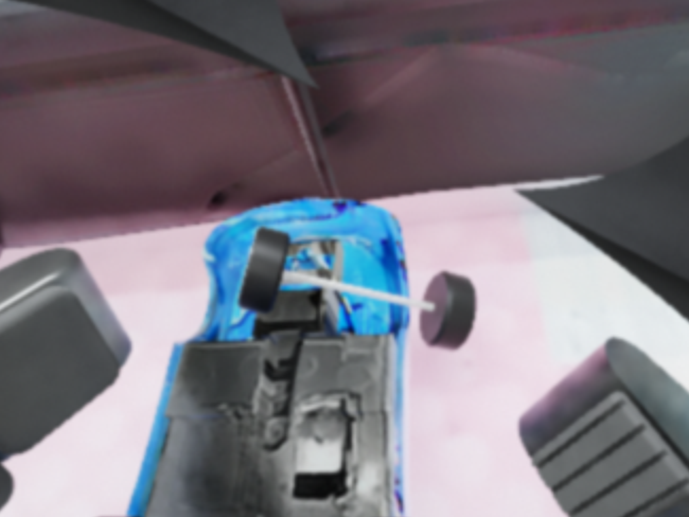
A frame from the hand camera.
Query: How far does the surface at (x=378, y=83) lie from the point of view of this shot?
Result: 5.0in
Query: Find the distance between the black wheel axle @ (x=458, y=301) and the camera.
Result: 4.8in
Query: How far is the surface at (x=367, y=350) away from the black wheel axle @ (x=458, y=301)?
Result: 1.0in
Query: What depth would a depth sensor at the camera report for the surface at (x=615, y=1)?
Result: 4.0in
